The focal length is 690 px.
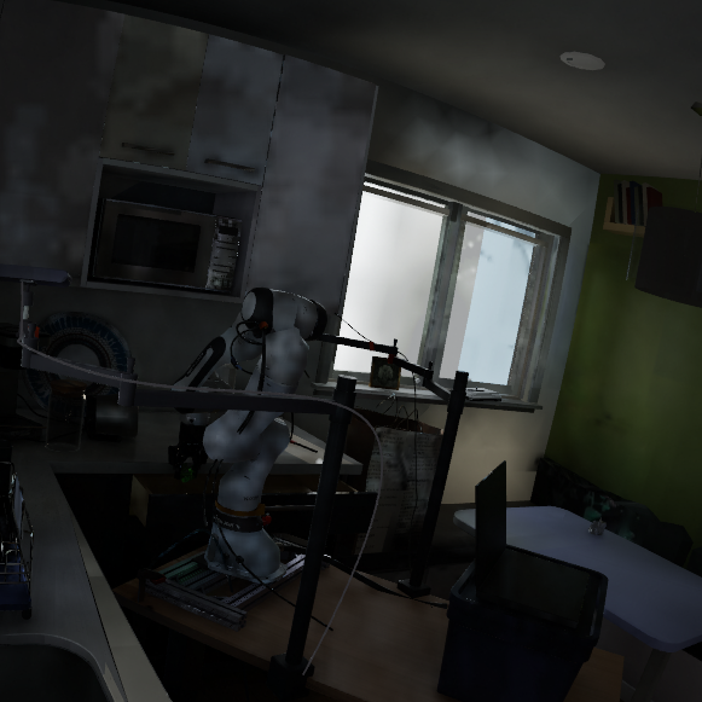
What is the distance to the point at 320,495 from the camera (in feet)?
4.175

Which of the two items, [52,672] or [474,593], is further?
[474,593]

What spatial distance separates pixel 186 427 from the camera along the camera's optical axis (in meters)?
1.954

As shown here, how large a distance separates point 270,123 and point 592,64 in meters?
1.163

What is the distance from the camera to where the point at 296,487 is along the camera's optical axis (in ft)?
8.529

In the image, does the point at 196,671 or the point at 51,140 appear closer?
the point at 196,671

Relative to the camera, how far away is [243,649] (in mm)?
1373

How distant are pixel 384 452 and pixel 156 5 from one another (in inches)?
76.63

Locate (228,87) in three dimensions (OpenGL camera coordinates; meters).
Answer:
(-0.391, 0.910, -2.231)

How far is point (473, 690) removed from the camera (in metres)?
1.296

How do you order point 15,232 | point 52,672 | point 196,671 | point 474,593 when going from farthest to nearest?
point 15,232 > point 196,671 > point 474,593 > point 52,672

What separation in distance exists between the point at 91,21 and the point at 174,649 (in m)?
1.936

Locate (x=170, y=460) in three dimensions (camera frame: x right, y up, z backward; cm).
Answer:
(-52.6, -31.7, -195.1)

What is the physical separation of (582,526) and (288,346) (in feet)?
6.125

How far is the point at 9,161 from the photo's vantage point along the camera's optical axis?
1.881m

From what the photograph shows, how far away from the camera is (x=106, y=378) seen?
3.416ft

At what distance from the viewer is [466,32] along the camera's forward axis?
7.352ft
